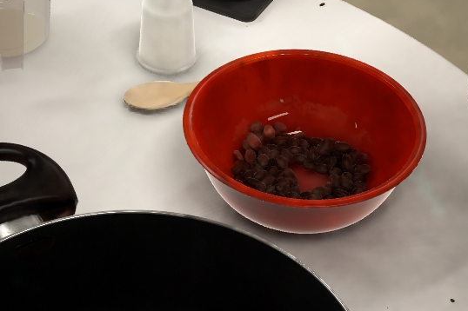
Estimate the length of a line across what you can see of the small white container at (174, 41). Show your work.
Real size ≈ 3.9 cm
Opposite edges: (140, 23), (193, 23)
Size in the image = 193 − 140 = 53 px
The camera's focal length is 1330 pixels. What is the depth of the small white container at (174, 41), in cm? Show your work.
Distance = focal length × real size / size in the image = 1330 × 3.9 / 53 = 97.9 cm
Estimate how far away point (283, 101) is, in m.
0.95
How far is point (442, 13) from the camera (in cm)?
235.3
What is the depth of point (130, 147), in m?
0.94
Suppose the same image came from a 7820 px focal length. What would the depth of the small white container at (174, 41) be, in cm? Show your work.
Distance = focal length × real size / size in the image = 7820 × 3.9 / 53 = 575.4 cm
